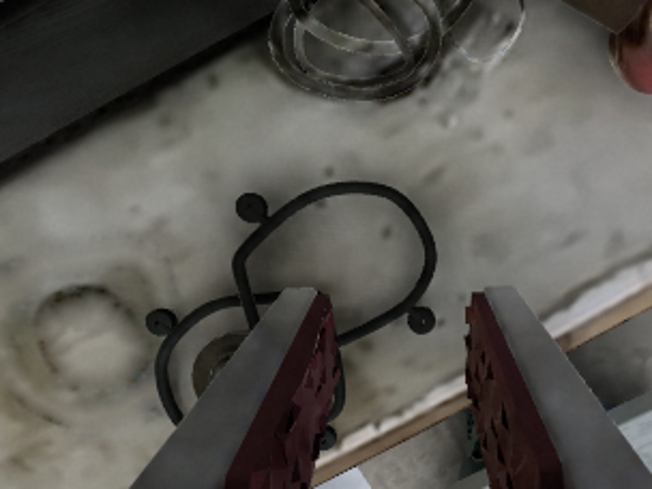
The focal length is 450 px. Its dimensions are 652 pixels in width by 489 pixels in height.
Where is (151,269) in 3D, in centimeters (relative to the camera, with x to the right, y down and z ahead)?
(-3.3, 0.6, 10.4)

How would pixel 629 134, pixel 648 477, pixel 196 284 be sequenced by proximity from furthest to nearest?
1. pixel 196 284
2. pixel 629 134
3. pixel 648 477

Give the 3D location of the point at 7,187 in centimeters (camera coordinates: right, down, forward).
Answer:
(-5.9, -1.0, 10.7)

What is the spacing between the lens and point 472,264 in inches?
3.57

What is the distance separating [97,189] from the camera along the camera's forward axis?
0.341 feet

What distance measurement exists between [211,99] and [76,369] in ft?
0.215

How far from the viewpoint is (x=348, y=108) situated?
0.300 ft

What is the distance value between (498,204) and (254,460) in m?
0.070

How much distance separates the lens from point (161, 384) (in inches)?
4.11

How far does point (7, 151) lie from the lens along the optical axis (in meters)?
0.100

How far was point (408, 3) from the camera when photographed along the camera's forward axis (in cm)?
8.7

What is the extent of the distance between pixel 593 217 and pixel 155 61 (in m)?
0.087

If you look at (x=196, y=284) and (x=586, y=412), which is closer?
(x=586, y=412)

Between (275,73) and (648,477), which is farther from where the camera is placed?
(275,73)

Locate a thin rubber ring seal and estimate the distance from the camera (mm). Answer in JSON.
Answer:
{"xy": [155, 318], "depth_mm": 103}

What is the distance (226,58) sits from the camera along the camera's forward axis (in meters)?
0.095

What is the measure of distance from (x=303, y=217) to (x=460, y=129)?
0.119 feet

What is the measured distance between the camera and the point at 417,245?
9.2cm
